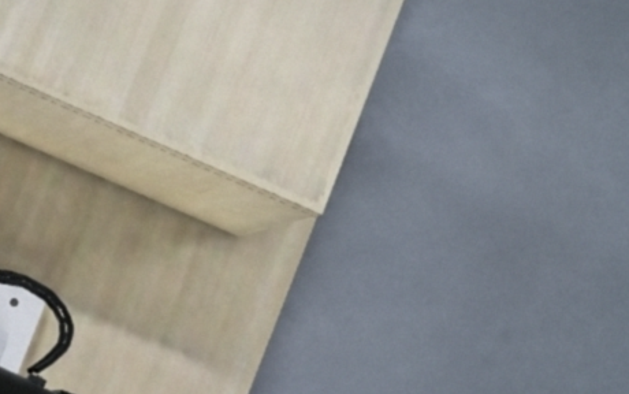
Question: how about the point at <142, 197>, is it farther than 3.9 m from the camera
Answer: no

Question: Quick one: depth of the point at <409, 10>?
Answer: about 2.46 m

Question: How far back from the lens is the point at <397, 147>?
Answer: about 2.44 m

Question: What distance is the point at <131, 54> from the camera at?
Answer: about 2.12 m

Question: Camera distance of the point at <271, 99>?
Answer: about 2.15 m

Question: Estimate the distance between the camera and the point at <18, 356>.
Answer: about 2.28 m

Question: What is the distance between the camera and the point at <216, 71>?
Answer: about 2.14 m

